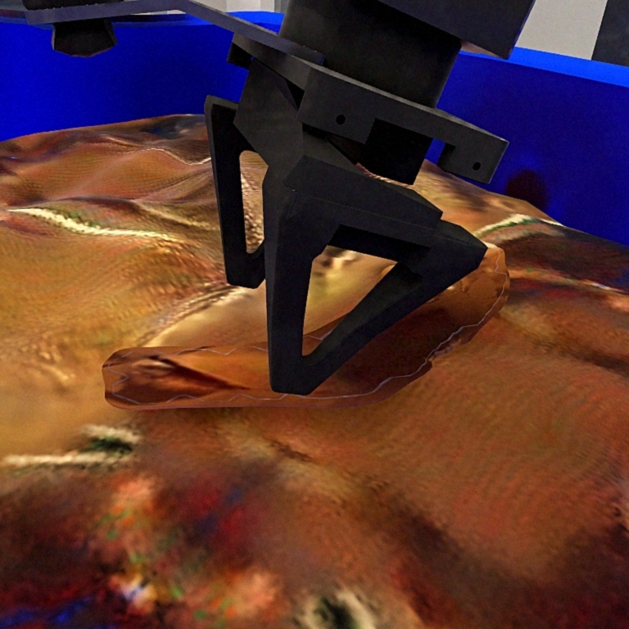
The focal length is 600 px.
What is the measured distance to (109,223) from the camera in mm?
399

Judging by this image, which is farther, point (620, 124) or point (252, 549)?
point (620, 124)

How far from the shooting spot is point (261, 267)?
268mm

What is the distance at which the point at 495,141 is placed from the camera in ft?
0.553

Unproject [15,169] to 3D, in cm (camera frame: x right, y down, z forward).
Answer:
(-25.7, -12.4, 51.1)

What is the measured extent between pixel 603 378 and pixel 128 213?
0.309m

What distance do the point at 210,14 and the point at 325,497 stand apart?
0.519 feet

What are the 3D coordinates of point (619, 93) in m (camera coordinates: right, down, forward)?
(0.206, -0.149, 0.402)

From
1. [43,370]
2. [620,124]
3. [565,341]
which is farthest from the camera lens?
[620,124]

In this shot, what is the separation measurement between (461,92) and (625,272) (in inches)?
8.50

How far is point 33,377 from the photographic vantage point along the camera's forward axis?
0.264m

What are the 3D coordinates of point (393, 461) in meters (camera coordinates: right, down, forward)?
(0.031, 0.058, 0.236)

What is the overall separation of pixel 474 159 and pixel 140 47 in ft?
1.877

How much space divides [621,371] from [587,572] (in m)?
0.130

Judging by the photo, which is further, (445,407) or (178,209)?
(178,209)

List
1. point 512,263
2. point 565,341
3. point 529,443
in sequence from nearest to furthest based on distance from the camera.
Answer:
point 529,443, point 565,341, point 512,263

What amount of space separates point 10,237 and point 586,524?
13.36 inches

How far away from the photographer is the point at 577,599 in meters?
0.185

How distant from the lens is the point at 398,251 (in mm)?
175

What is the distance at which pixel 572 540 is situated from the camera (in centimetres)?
20.1

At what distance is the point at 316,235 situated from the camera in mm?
156

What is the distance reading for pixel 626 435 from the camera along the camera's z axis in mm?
255

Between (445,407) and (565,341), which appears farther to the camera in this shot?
(565,341)
